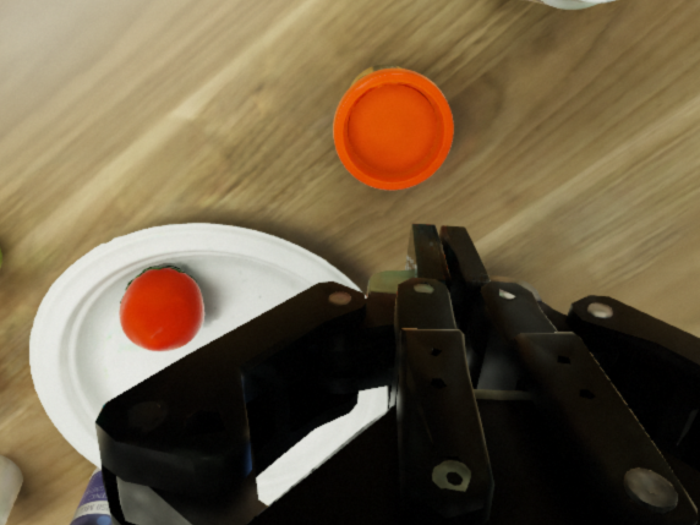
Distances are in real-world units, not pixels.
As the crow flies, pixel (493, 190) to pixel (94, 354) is 26.0cm.
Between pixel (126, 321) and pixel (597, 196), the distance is 26.3cm.
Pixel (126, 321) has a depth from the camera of 30.6cm.
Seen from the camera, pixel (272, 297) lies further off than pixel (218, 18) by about 6.9cm.
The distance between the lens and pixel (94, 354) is 36.3cm.
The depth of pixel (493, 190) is 32.1cm.
